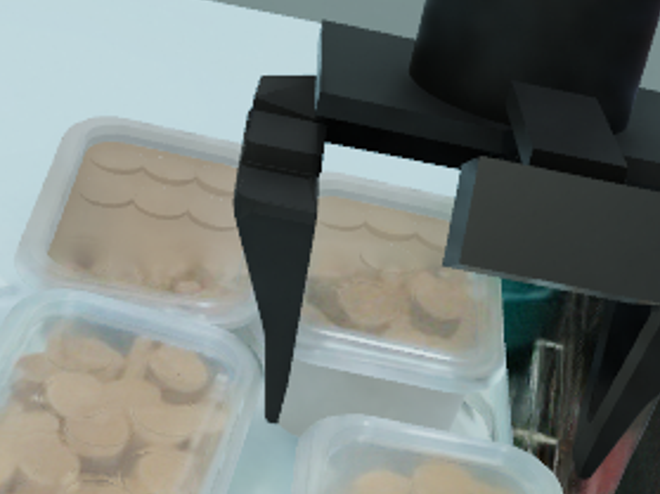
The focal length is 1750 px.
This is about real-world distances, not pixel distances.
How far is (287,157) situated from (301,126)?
21 mm

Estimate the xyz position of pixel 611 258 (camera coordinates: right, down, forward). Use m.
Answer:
(0.056, 0.002, 0.350)

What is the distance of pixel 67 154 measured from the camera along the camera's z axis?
612 millimetres

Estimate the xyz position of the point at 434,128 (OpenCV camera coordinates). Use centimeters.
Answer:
(2.5, -2.8, 41.2)

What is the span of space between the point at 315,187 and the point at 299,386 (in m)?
0.149

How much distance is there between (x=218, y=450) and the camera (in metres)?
0.492

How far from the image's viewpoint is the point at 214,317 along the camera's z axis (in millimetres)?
552

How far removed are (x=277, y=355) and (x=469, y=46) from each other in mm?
95

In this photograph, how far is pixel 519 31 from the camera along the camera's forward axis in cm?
40.9

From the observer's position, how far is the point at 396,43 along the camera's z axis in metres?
0.463

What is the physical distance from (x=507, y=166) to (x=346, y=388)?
226 mm

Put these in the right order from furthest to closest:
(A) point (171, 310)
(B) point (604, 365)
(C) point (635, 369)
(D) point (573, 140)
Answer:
(A) point (171, 310), (B) point (604, 365), (C) point (635, 369), (D) point (573, 140)

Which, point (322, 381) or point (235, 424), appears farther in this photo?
point (322, 381)

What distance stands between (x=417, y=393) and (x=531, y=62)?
0.584 feet

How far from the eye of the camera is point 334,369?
56.0 cm

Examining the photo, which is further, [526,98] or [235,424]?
[235,424]

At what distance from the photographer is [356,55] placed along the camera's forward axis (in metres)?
0.444

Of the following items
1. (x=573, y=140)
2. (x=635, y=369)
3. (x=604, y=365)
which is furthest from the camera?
(x=604, y=365)

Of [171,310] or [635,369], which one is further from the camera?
[171,310]

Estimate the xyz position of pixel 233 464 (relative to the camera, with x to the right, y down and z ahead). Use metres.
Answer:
(-0.027, 0.062, 0.494)

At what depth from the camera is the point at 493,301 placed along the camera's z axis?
0.590m

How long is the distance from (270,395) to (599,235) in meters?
0.138

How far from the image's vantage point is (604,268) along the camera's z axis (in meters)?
0.350
